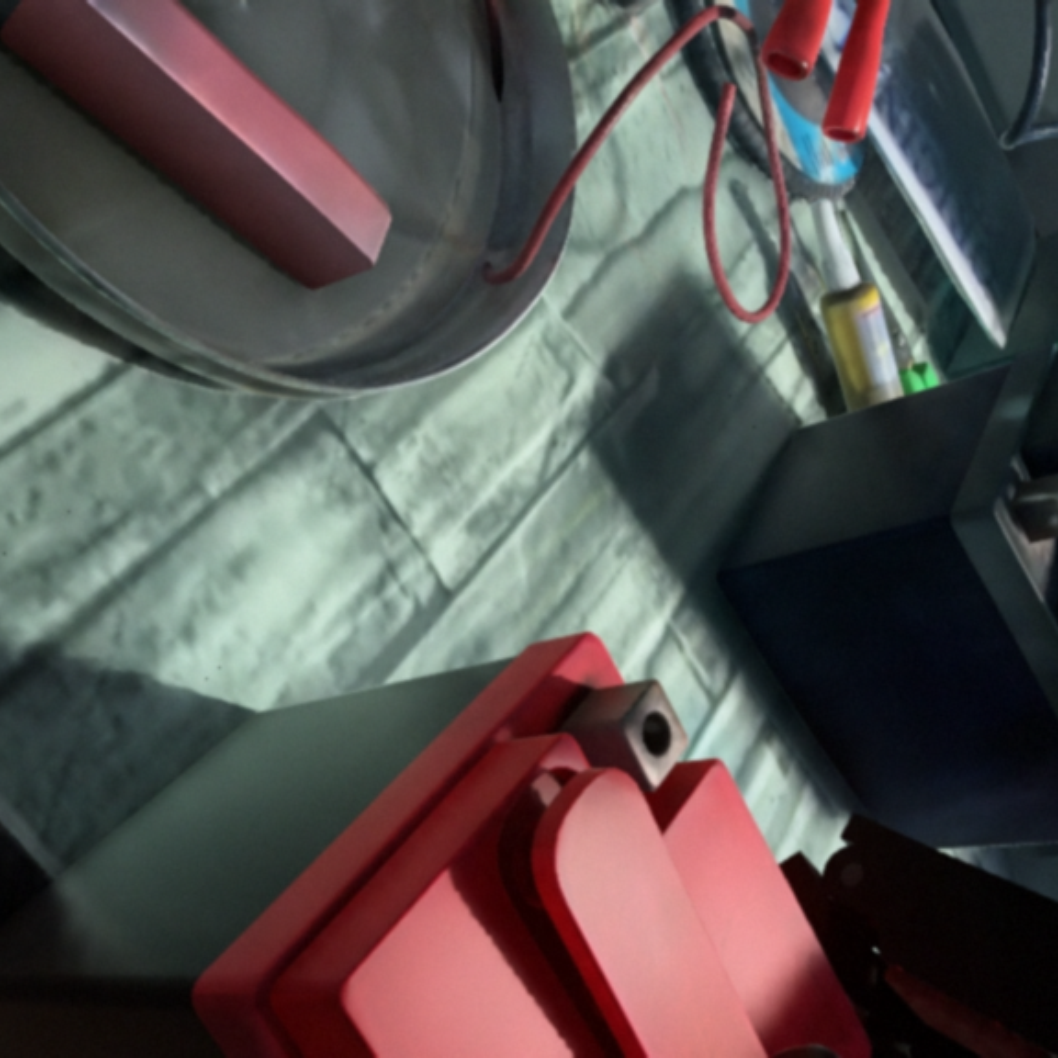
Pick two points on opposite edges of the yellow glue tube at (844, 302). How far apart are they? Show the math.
Actual size ≈ 1.7 cm
Opposite edges: (819, 309), (877, 295)
Size in pixels = sqrt((877 - 819)^2 + (309 - 295)^2) = 60 px
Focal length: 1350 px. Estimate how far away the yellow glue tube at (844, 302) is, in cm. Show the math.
Depth = focal length * actual size / size in pixels = 1350 * 1.7 / 60 = 38.2 cm
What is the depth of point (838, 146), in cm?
43.2
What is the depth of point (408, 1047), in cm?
13.6
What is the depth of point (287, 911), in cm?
14.9
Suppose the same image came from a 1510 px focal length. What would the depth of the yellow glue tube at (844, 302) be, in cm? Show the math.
Depth = focal length * actual size / size in pixels = 1510 * 1.7 / 60 = 42.8 cm
